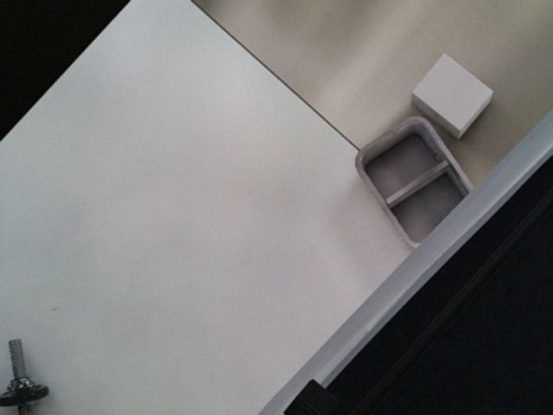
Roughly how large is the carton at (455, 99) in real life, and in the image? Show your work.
True size ~ 11.8 cm
Endpoints: (425, 75), (476, 116)
Size in pixels = sqrt((476 - 425)**2 + (116 - 75)**2) = 65 px
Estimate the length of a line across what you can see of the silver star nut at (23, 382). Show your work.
True size ~ 4.9 cm
Endpoints: (7, 386), (34, 381)
Size in pixels = sqrt((34 - 7)**2 + (386 - 381)**2) = 27 px
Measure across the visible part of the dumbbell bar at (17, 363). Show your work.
True size ~ 7.0 cm
Endpoints: (14, 339), (20, 378)
Size in pixels = sqrt((20 - 14)**2 + (378 - 339)**2) = 39 px
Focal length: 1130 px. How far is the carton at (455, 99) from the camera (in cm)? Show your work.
Depth = focal length * true size / size in pixels = 1130 * 11.8 / 65 = 205.1 cm
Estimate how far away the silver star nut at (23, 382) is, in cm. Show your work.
Depth = focal length * true size / size in pixels = 1130 * 4.9 / 27 = 205.1 cm
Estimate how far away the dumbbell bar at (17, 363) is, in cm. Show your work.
Depth = focal length * true size / size in pixels = 1130 * 7.0 / 39 = 202.8 cm
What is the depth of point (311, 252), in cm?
204.0
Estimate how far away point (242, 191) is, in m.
2.07
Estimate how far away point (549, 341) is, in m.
2.69
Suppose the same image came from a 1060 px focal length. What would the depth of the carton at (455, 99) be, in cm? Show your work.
Depth = focal length * true size / size in pixels = 1060 * 11.8 / 65 = 192.4 cm
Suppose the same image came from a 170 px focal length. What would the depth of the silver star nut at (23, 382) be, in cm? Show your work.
Depth = focal length * true size / size in pixels = 170 * 4.9 / 27 = 30.9 cm
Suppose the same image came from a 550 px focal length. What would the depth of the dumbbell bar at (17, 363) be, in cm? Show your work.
Depth = focal length * true size / size in pixels = 550 * 7.0 / 39 = 98.7 cm
